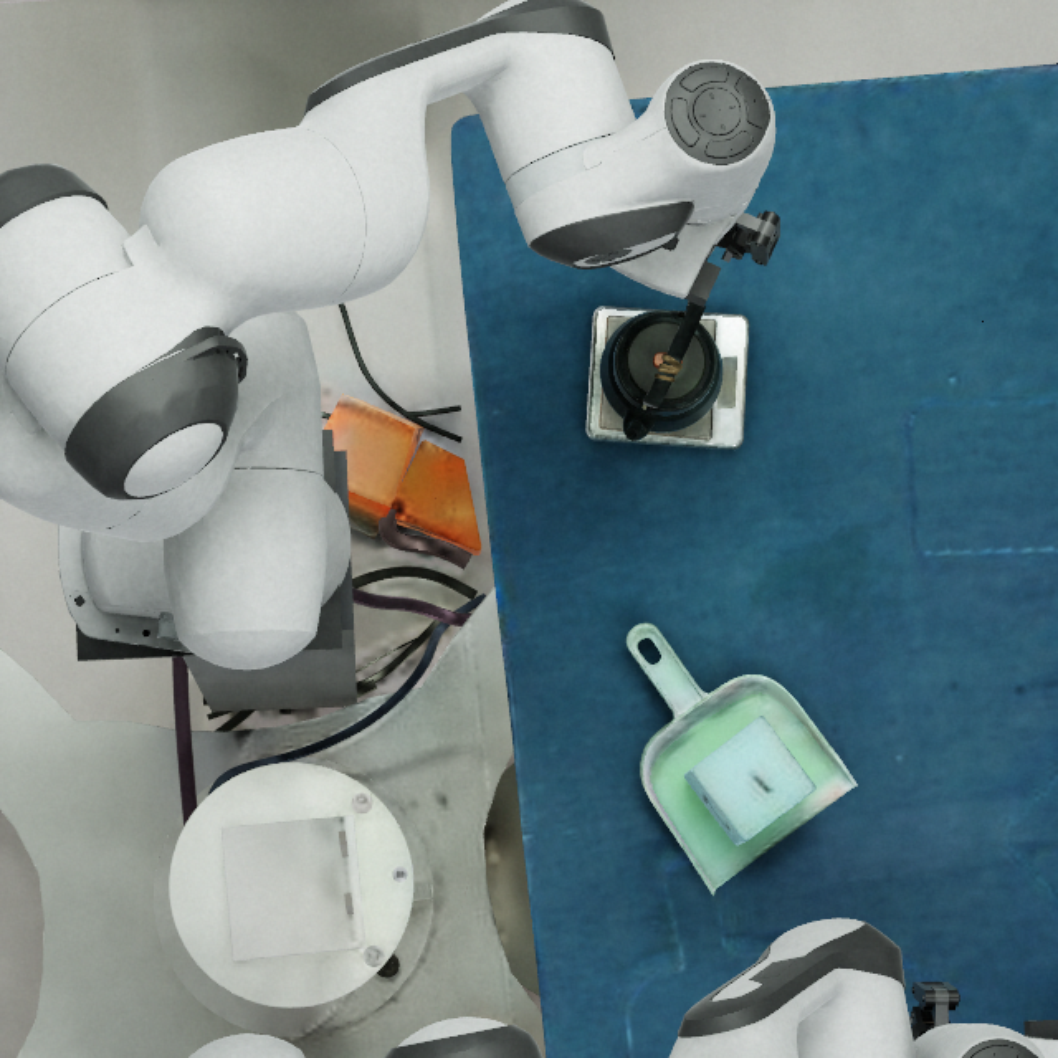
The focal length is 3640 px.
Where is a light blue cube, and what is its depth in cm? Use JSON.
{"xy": [741, 784], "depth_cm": 272.6}
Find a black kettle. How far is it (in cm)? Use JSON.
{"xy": [622, 395], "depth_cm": 277.5}
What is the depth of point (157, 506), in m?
2.29
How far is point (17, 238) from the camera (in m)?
2.13
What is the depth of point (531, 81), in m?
2.36
